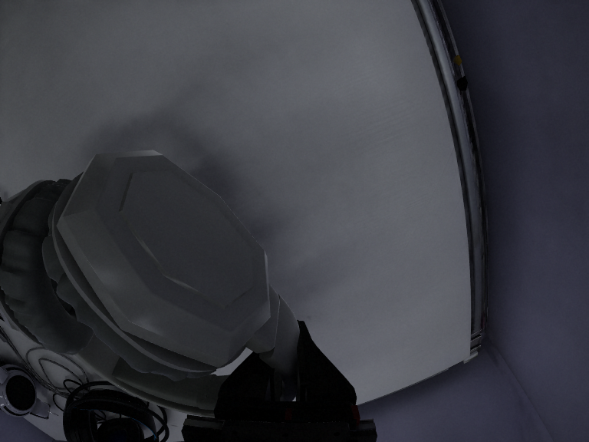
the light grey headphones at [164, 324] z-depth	89 mm
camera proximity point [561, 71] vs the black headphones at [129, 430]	Point [561, 71]
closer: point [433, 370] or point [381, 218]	Point [381, 218]
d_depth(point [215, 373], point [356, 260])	68 mm
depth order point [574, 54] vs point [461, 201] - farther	Point [461, 201]
